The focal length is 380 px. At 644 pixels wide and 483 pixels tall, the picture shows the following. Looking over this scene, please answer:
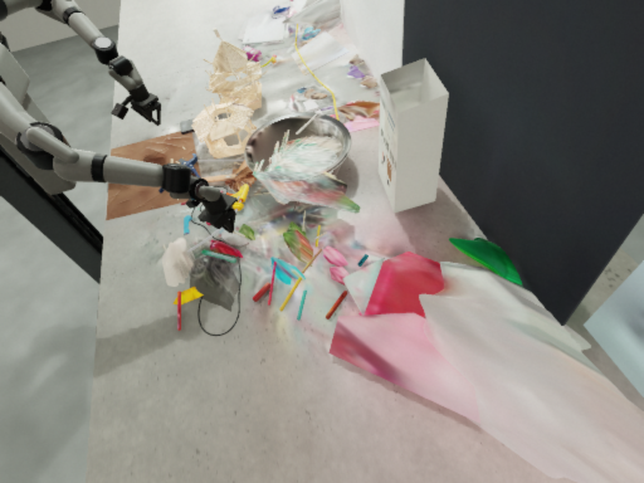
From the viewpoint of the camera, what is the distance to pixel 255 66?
1.497 metres

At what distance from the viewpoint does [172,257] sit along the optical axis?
109.0cm

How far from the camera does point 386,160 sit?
1067 millimetres

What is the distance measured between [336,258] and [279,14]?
1639mm

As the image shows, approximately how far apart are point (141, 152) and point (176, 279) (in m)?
0.651

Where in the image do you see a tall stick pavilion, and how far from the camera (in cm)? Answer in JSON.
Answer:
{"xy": [228, 64], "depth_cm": 138.0}

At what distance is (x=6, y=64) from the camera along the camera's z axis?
102.4 cm

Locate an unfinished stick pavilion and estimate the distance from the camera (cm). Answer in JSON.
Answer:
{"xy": [203, 131], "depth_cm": 129.1}

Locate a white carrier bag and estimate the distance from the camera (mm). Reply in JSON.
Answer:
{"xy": [405, 164], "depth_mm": 972}

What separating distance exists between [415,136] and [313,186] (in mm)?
311

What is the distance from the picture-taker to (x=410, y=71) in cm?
97.8

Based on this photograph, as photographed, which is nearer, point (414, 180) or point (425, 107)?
point (425, 107)

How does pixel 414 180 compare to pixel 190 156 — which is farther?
pixel 190 156

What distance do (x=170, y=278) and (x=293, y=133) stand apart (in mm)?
635

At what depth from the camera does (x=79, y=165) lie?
826 mm

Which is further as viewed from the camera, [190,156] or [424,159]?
[190,156]

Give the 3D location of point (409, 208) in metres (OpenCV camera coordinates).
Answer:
(0.254, -0.097, 1.112)

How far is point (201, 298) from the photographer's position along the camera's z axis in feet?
3.309

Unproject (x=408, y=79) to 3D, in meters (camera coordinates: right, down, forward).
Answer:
(0.224, -0.420, 0.994)

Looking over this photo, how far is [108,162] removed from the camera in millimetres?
843
